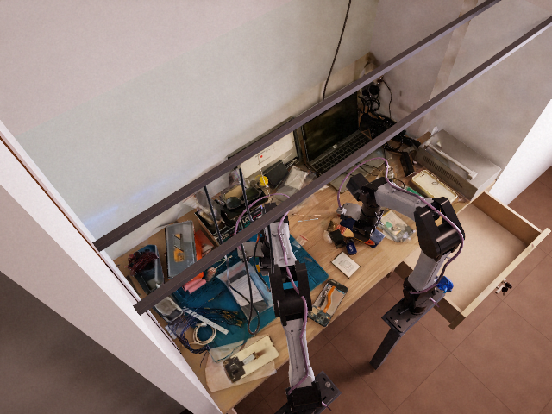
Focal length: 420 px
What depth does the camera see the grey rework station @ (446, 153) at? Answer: Around 157 centimeters
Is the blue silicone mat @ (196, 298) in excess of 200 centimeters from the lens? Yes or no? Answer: No
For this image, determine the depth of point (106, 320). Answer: Around 47 centimeters
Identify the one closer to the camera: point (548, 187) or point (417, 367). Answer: Point (417, 367)
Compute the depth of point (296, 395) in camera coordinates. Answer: Around 106 centimeters
